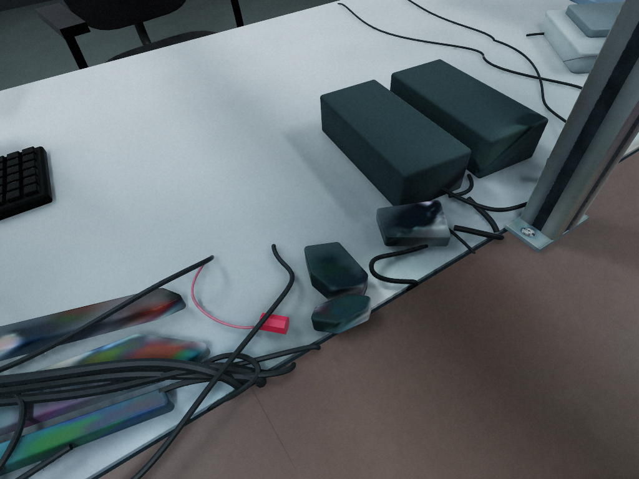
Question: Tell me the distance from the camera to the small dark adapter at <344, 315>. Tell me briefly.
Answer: Close to 31.0 cm.

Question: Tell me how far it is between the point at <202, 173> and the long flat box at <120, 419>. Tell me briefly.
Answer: approx 30.9 cm

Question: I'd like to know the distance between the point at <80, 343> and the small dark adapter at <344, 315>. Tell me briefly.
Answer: I get 24.0 cm.

